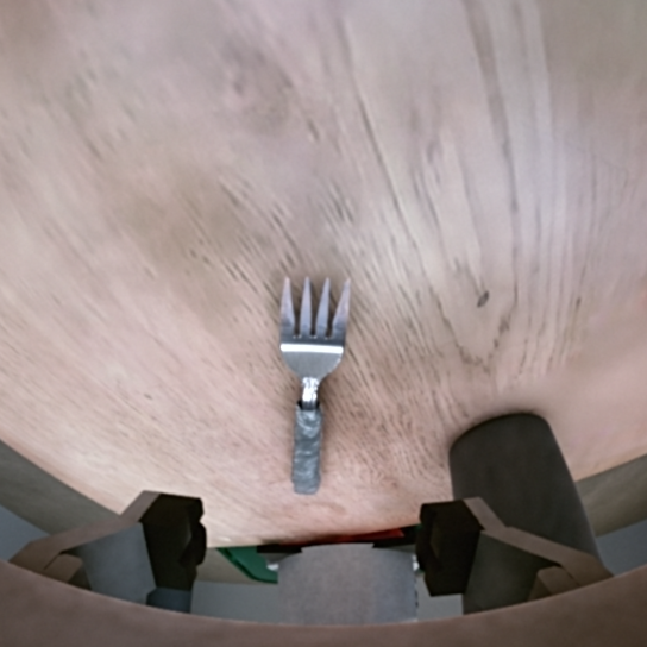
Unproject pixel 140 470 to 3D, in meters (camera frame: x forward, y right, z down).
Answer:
(0.245, -0.136, 0.106)

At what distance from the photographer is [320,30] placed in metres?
0.08

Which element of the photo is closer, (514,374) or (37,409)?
(514,374)

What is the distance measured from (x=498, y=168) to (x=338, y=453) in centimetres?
17.7

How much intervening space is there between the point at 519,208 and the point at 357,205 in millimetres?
55

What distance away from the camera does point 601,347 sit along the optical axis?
0.16 meters

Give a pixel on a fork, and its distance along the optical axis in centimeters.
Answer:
(300,355), 15.6 centimeters

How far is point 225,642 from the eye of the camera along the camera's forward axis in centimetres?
2.9

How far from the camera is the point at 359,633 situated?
0.104 ft

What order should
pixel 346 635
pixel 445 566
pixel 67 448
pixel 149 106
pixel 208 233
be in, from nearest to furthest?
pixel 346 635
pixel 445 566
pixel 149 106
pixel 208 233
pixel 67 448

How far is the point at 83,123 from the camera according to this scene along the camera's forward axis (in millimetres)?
92

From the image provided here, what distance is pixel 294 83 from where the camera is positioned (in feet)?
0.29

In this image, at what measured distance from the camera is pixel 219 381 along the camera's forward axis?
17.3cm

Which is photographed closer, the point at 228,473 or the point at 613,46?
the point at 613,46

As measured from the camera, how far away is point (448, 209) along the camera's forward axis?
0.378 feet

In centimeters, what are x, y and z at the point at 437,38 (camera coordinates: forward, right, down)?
(7.9, 2.9, -7.7)

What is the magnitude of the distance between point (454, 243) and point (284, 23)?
88mm
